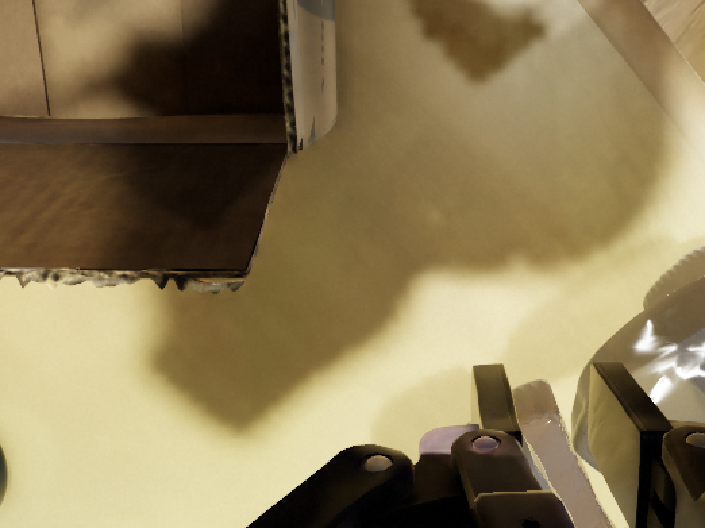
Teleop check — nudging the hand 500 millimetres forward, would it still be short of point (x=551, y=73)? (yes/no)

no

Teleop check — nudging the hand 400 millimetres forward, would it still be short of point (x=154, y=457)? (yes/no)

no

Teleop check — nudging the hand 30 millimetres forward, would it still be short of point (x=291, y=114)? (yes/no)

no

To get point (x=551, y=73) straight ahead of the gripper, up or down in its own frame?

Move up.

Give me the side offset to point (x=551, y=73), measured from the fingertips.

About 4.0 centimetres right, I think.

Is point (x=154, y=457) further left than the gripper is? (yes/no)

yes

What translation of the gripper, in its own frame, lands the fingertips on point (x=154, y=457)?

You'd move 18.7 centimetres left, 14.8 centimetres down and 24.1 centimetres forward.

